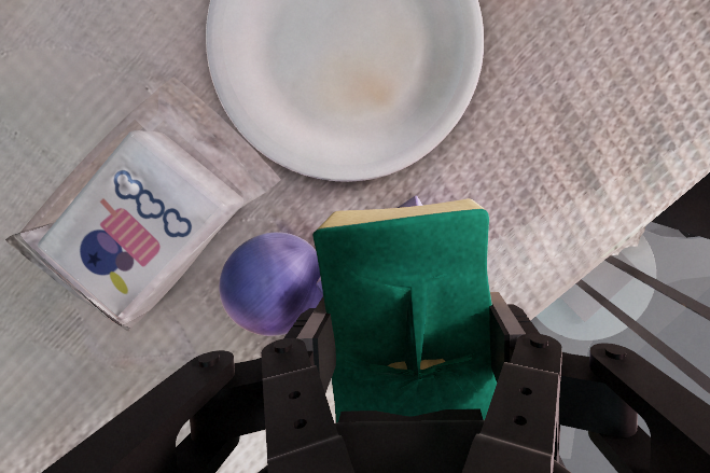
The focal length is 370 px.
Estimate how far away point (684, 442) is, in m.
0.071
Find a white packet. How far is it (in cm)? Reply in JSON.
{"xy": [200, 163], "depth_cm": 22.9}
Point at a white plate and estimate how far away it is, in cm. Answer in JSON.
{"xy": [385, 29], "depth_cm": 24.2}
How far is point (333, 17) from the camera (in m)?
0.242
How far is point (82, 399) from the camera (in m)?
0.273
